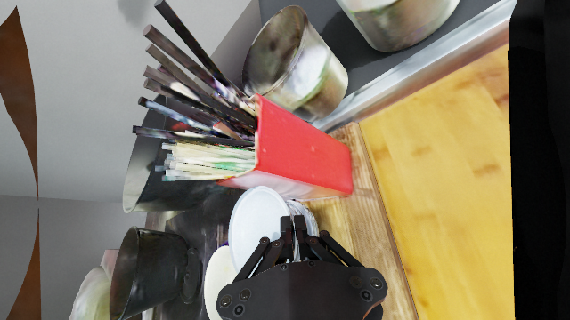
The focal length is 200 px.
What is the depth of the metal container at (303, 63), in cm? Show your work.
Actual size ≈ 15.6 cm
Endpoints: (253, 41), (347, 83)
Size in the image = √((347 − 253)² + (83 − 41)²) = 103 px
Depth = focal length × actual size ÷ size in the image = 200 × 15.6 ÷ 103 = 30.3 cm
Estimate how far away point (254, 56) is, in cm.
31.4
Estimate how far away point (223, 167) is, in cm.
18.6
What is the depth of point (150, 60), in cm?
88.5
